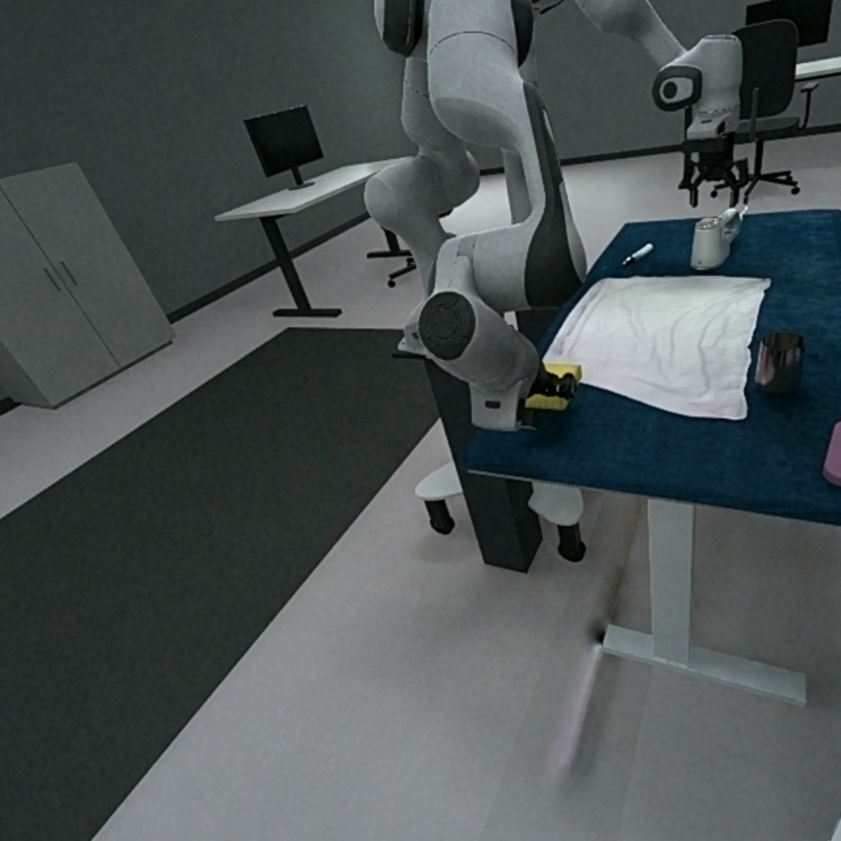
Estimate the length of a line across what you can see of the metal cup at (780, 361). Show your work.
Physical span ≈ 10.0 cm
Edge pixels: (777, 394), (783, 332)
Apparent span = sqrt((783 - 777)^2 + (394 - 332)^2) = 62 px
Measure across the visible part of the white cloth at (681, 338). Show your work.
Physical span ≈ 40.3 cm
Edge pixels: (567, 317), (750, 351)
Apparent span = sqrt((750 - 567)^2 + (351 - 317)^2) = 186 px
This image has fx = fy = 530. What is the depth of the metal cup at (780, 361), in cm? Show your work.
Depth = focal length * physical span / apparent span = 530 * 10.0 / 62 = 85.5 cm
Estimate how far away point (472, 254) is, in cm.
58.9
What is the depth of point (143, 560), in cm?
189.8
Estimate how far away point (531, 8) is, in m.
0.719
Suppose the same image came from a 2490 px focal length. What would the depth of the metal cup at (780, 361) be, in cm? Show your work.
Depth = focal length * physical span / apparent span = 2490 * 10.0 / 62 = 401.6 cm
